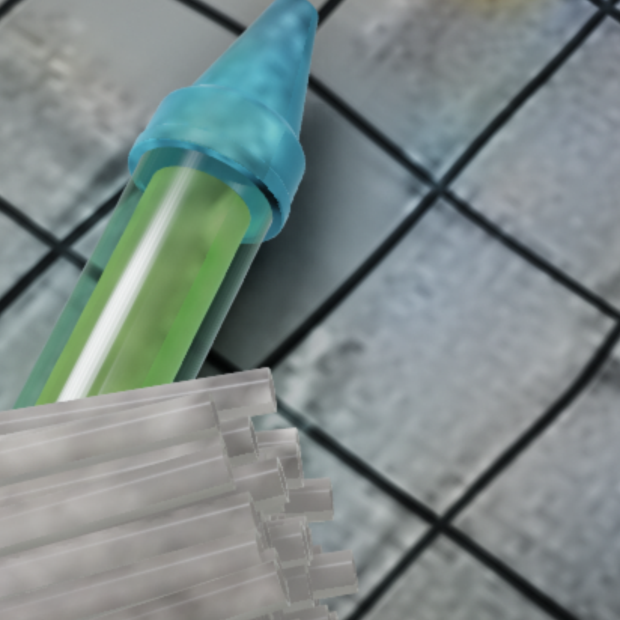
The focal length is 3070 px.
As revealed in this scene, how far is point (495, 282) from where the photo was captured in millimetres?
488

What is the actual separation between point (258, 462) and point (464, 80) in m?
0.146

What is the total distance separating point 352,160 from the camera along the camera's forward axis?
0.497 metres

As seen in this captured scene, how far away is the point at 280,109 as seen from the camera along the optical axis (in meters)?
0.475

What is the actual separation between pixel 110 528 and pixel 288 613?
2.7cm

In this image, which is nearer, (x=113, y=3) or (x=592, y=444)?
(x=592, y=444)

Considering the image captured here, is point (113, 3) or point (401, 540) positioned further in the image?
point (113, 3)

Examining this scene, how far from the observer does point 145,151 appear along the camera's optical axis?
472mm

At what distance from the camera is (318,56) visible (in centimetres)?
50.7

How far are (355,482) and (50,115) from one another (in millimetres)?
82

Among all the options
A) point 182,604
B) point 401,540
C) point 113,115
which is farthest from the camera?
point 113,115

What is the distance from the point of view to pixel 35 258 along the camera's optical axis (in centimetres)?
48.6

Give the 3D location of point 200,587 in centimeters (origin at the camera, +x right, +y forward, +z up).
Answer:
(-1.3, 36.1, -3.3)

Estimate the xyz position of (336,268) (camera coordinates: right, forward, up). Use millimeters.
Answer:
(4, 488, 7)

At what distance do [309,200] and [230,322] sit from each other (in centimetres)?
2.6

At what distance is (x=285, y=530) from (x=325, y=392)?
95 mm

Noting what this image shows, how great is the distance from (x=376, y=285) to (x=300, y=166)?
25mm

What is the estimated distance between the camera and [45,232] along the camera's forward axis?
48.9cm

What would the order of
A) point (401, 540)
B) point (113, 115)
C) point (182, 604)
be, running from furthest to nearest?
point (113, 115) → point (401, 540) → point (182, 604)

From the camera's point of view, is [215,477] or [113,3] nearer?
[215,477]

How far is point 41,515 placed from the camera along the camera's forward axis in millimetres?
370

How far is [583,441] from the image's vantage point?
47.5 cm

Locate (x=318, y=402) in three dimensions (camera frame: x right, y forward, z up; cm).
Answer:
(0.1, 47.6, -1.4)
